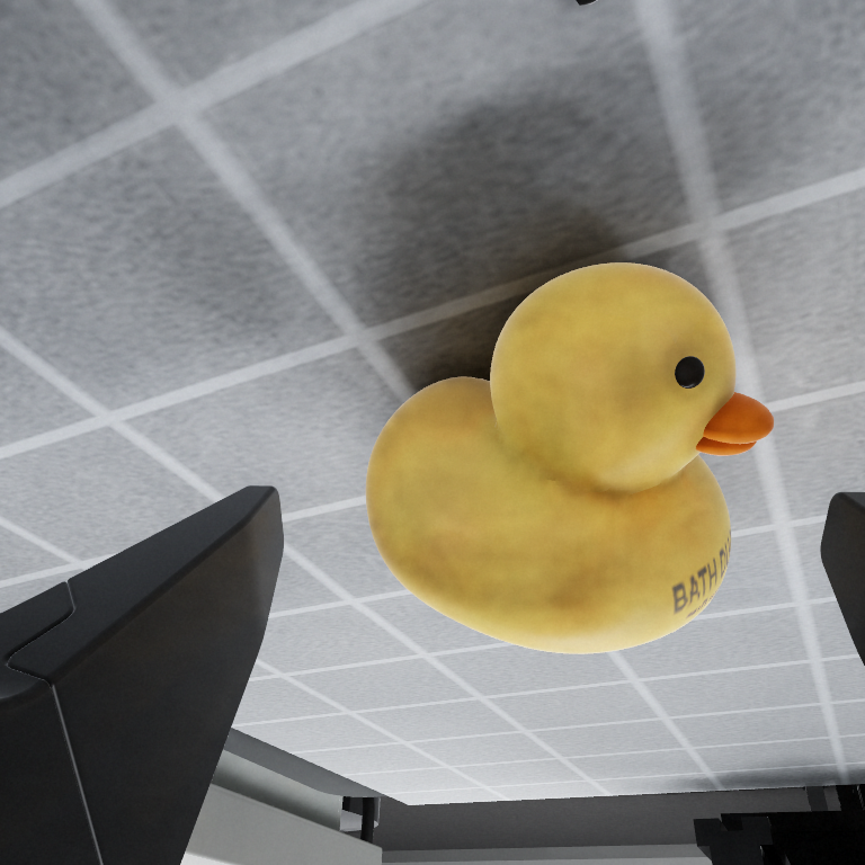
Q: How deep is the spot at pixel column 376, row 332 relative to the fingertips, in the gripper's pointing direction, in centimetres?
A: 0.9 cm
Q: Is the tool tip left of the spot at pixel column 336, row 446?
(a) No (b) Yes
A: (a)
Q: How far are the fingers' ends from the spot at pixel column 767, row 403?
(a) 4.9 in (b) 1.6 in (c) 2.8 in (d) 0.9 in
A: (b)
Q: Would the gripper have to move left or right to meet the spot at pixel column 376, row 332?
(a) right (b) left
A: (b)
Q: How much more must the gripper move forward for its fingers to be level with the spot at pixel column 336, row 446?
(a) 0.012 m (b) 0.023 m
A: (b)
